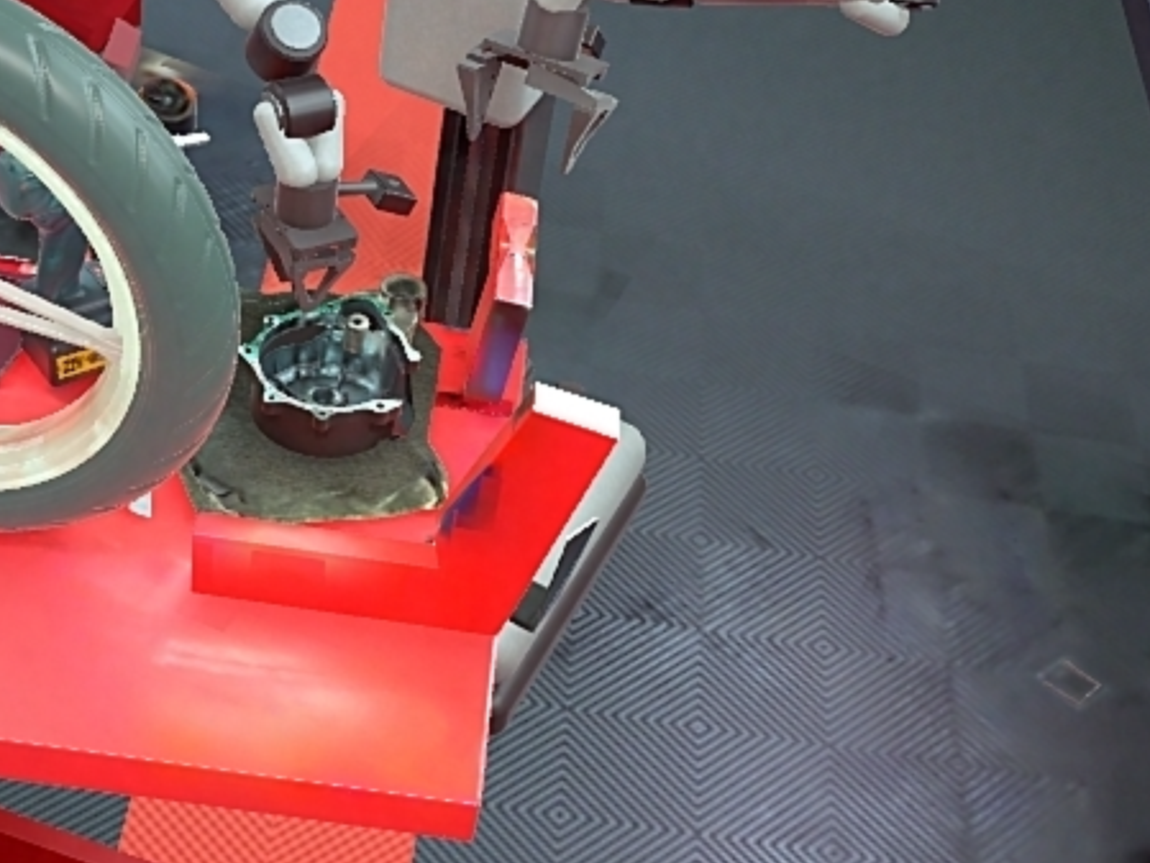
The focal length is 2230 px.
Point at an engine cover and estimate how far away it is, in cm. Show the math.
Location: (339, 377)
Opposite edges: (249, 406), (412, 350)
Size in the image = sqrt((412 - 249)^2 + (406 - 350)^2) = 172 px
Actual size: about 16.4 cm
Distance from the camera = focal length * actual size / size in the image = 2230 * 16.4 / 172 = 212.6 cm
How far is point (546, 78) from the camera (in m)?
1.959
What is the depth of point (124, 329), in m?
1.752
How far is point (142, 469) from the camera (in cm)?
183.9
